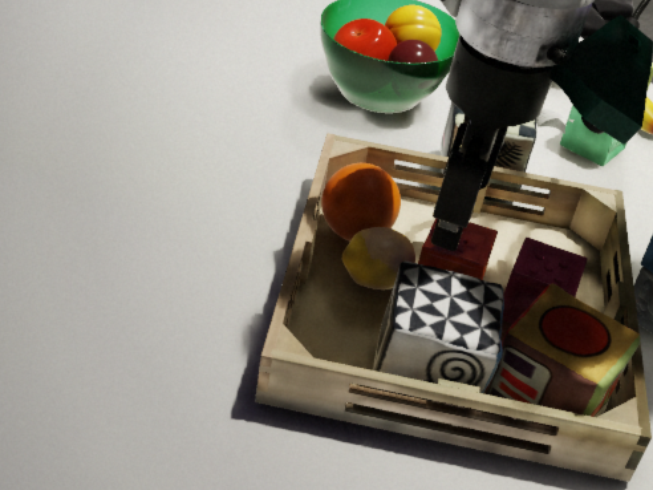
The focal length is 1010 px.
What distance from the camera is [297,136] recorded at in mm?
1035

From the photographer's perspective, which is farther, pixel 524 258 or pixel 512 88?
pixel 524 258

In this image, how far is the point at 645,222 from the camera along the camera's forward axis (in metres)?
0.998

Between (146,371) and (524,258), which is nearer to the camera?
(146,371)

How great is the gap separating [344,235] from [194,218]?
0.139m

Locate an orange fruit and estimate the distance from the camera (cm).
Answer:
(362,187), 86.3 cm

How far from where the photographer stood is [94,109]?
3.359ft

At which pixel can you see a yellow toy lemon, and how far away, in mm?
(366, 259), 830 mm

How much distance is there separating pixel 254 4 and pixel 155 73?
21.0cm

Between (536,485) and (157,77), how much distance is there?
60.1cm

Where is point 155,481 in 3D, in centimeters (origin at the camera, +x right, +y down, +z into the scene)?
(-11.7, 16.1, 69.2)

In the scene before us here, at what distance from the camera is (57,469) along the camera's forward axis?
0.689 metres

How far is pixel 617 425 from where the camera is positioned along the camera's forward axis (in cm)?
71.3

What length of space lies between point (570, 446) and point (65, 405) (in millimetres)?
365

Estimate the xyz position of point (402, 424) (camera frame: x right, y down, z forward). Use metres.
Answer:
(0.056, 0.131, 0.741)

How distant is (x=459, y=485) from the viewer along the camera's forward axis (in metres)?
0.723

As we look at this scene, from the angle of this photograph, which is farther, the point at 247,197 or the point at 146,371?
the point at 247,197

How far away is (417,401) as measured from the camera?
73.1 centimetres

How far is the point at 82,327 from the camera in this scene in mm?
792
